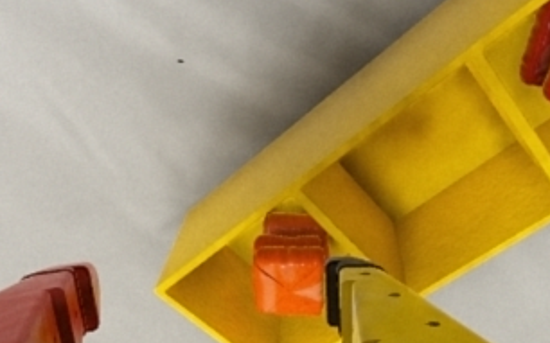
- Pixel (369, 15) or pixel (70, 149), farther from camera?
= pixel (70, 149)
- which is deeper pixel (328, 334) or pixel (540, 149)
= pixel (328, 334)
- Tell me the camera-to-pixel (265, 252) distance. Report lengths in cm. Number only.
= 14.6
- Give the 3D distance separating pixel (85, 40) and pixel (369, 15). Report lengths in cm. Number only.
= 7.7
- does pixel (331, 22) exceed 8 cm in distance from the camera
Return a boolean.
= True
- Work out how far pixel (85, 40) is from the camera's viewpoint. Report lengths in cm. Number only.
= 15.2
